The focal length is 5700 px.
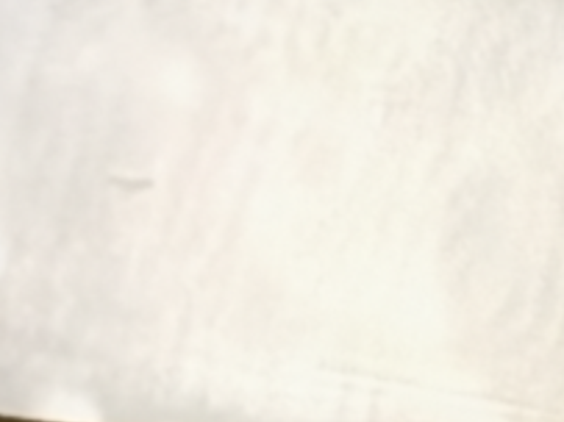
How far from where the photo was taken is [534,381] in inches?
45.75

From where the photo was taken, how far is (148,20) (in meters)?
1.169

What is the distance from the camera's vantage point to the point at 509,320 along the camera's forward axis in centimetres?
116.4

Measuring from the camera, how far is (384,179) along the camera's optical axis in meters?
1.166

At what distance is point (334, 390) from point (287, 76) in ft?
0.213

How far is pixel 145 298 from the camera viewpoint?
116.3cm

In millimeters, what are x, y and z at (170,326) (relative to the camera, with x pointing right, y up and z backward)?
(-23, -24, -1163)

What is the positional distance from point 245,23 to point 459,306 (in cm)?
7.3

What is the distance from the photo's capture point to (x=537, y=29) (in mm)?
1164

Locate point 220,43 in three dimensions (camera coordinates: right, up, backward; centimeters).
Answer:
(-1.3, 3.4, -116.8)

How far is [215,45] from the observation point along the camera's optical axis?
1.168 metres

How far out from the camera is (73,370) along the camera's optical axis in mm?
1159

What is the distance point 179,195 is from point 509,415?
0.081 metres

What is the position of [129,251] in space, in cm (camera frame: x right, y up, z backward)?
(-3.1, -0.8, -116.4)

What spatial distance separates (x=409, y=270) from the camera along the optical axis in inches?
45.91

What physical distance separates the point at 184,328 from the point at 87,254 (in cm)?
2.5

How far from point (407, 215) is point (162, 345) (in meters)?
0.057
